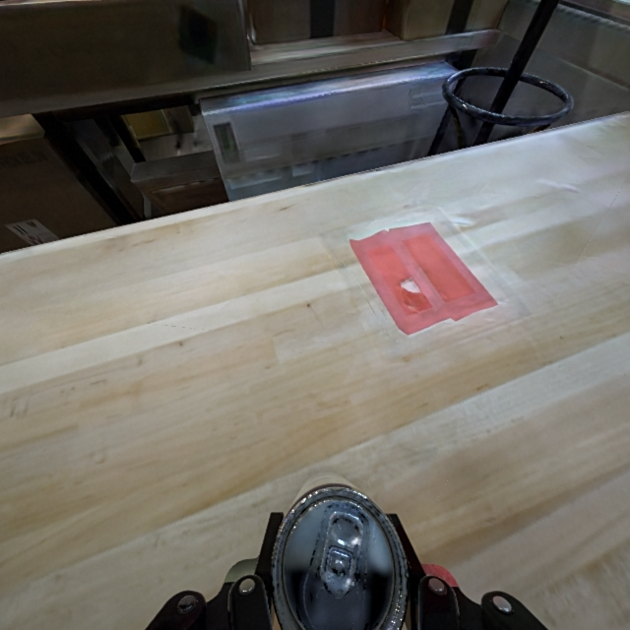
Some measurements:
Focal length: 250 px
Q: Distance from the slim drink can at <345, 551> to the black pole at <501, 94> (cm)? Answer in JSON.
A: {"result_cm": 101.2}
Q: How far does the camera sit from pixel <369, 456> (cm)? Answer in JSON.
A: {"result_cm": 23.2}
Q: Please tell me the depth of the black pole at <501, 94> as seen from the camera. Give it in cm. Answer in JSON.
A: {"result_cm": 67.3}
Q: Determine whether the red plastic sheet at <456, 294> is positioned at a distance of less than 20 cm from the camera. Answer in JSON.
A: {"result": false}
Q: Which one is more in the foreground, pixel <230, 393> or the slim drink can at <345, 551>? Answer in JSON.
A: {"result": "slim drink can at <345, 551>"}
